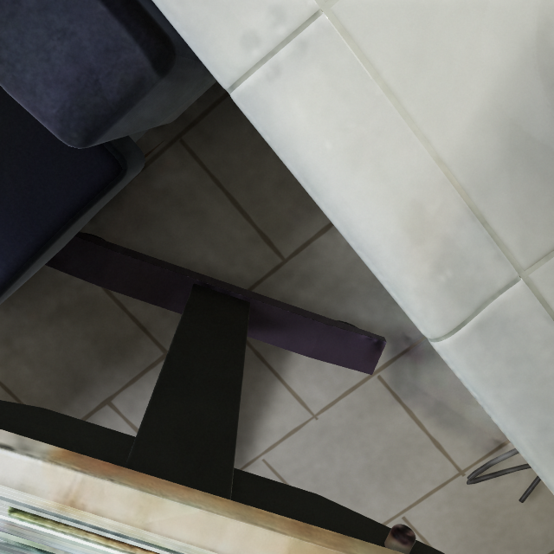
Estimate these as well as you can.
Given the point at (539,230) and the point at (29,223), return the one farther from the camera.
the point at (29,223)
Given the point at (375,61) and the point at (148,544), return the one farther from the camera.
the point at (148,544)
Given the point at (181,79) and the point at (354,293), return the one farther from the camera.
the point at (354,293)
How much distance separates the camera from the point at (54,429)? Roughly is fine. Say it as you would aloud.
sixty-five centimetres
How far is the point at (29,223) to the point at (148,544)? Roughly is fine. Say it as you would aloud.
forty-three centimetres
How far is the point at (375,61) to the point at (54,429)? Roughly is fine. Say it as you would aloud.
fifty-one centimetres
